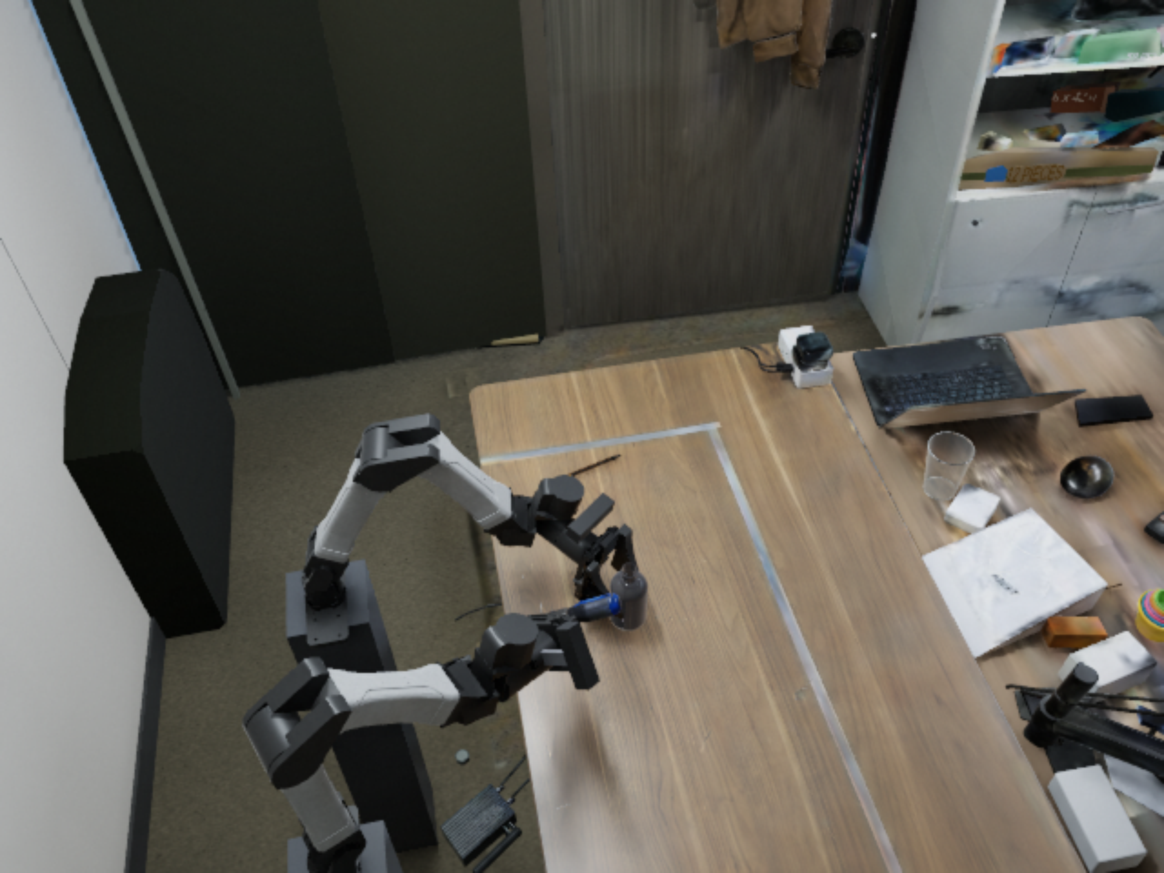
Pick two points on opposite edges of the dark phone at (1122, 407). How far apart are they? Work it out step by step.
True span: about 15.0 cm
Endpoints: (1077, 413), (1149, 405)
Span in pixels = sqrt((1149 - 1077)^2 + (413 - 405)^2) = 72 px
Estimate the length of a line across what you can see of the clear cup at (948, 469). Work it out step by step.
True span: about 12.8 cm
Endpoints: (945, 499), (953, 433)
Span in pixels = sqrt((953 - 945)^2 + (499 - 433)^2) = 66 px
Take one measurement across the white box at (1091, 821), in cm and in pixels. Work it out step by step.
True span: about 8.4 cm
Endpoints: (1069, 832), (1122, 806)
Span in pixels = sqrt((1122 - 1069)^2 + (832 - 806)^2) = 59 px
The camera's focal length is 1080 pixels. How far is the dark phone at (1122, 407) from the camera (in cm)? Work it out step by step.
Distance = focal length * true span / span in pixels = 1080 * 15.0 / 72 = 225.0 cm
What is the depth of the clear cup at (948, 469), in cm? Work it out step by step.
Distance = focal length * true span / span in pixels = 1080 * 12.8 / 66 = 209.5 cm
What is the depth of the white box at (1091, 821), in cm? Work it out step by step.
Distance = focal length * true span / span in pixels = 1080 * 8.4 / 59 = 153.8 cm
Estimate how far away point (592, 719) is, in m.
1.704
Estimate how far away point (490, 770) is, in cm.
260.2
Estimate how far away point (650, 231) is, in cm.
353.0
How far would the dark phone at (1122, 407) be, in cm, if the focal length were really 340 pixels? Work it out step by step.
Distance = focal length * true span / span in pixels = 340 * 15.0 / 72 = 70.8 cm
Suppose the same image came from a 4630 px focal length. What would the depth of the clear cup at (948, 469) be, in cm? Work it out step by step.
Distance = focal length * true span / span in pixels = 4630 * 12.8 / 66 = 897.9 cm
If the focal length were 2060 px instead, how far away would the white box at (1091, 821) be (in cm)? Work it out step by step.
Distance = focal length * true span / span in pixels = 2060 * 8.4 / 59 = 293.3 cm
